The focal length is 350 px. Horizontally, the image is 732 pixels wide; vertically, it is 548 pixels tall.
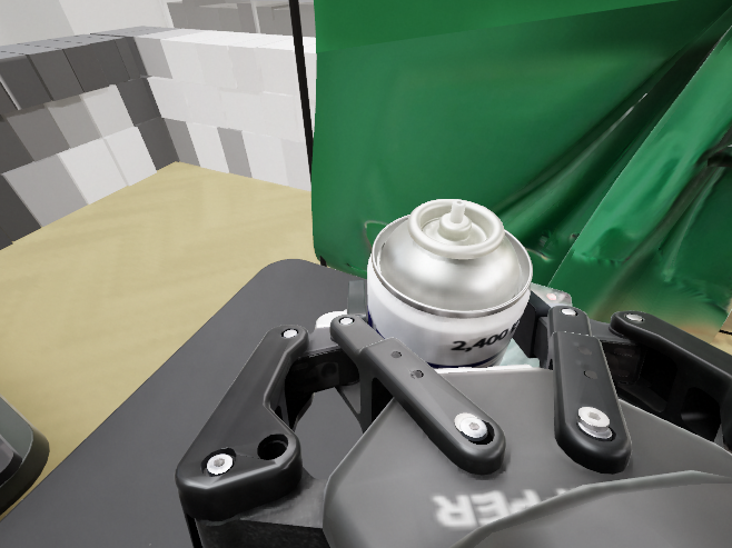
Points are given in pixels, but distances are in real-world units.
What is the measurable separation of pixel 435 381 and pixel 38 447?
431 mm

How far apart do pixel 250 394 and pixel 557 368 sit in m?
0.076

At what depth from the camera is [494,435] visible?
0.067 m

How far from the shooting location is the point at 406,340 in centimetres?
12.1

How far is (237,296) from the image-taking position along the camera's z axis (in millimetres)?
467

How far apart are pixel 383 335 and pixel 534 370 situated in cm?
5.4

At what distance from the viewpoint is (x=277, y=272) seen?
50.1cm

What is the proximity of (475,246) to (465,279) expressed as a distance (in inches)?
0.43

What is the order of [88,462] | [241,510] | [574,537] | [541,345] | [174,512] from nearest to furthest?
1. [574,537]
2. [241,510]
3. [541,345]
4. [174,512]
5. [88,462]

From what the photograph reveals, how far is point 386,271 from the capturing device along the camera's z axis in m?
0.122

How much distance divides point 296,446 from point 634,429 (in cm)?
7.1

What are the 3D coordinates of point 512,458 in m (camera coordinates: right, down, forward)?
(0.029, 0.037, 0.069)

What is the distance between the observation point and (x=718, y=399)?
8.7 centimetres

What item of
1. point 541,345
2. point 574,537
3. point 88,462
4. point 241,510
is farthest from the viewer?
point 88,462

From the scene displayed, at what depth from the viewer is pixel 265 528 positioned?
0.218ft

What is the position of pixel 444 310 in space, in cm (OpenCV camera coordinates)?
(2.4, 1.2, 10.6)

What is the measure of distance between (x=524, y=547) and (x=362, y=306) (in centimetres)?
10.2

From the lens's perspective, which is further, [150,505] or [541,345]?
[150,505]

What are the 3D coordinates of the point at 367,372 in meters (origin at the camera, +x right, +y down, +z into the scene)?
(0.001, 0.028, 0.096)

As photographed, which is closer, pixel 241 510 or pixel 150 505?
pixel 241 510

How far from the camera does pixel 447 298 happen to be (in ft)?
0.357

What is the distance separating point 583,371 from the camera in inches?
3.31

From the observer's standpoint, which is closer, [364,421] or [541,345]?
[364,421]
